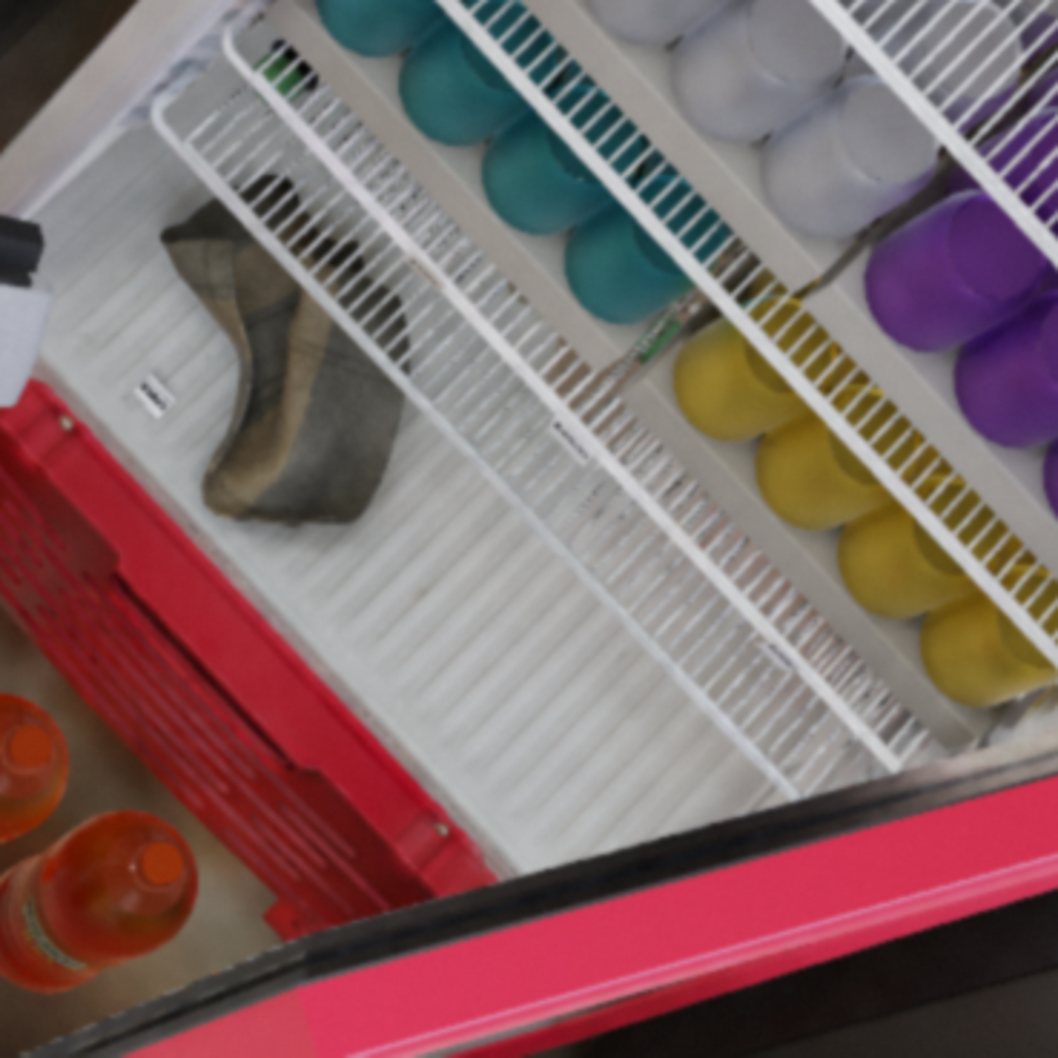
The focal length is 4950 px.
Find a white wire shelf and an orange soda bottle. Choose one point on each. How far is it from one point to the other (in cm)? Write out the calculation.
White wire shelf: at (506, 488), depth ≈ 284.0 cm
Orange soda bottle: at (78, 916), depth ≈ 325.1 cm
Offset in the image plane ≈ 38.6 cm
Depth offset = 325.1 - 284.0 = 41.1 cm
Total distance = √(offset in the image plane² + depth offset²) = √(38.6² + 41.1²) = 56.4 cm
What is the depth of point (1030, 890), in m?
2.55
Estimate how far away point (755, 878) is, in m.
1.82
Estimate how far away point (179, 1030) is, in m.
1.89
